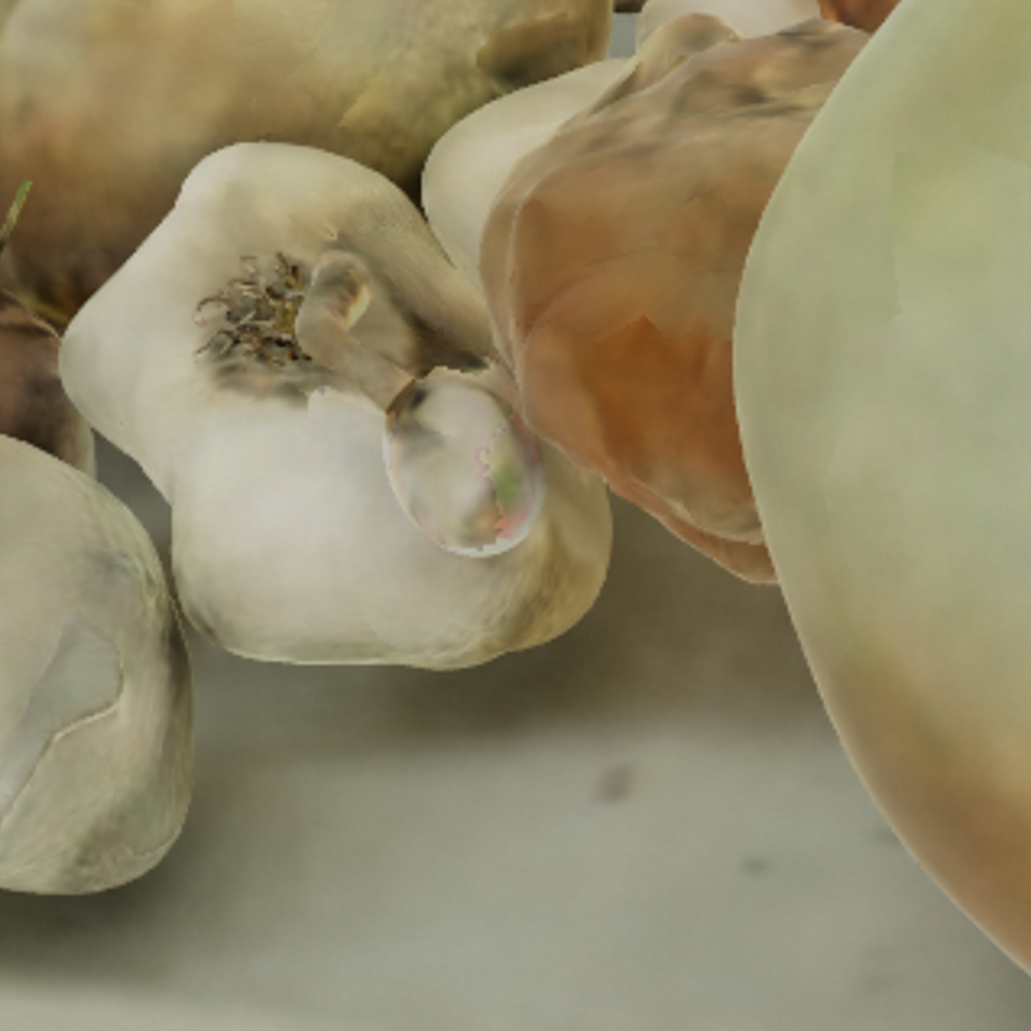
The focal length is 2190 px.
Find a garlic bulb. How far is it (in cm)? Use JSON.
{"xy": [380, 484], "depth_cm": 19.5}
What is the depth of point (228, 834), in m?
0.19
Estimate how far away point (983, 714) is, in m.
0.11
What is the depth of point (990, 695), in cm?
11.3
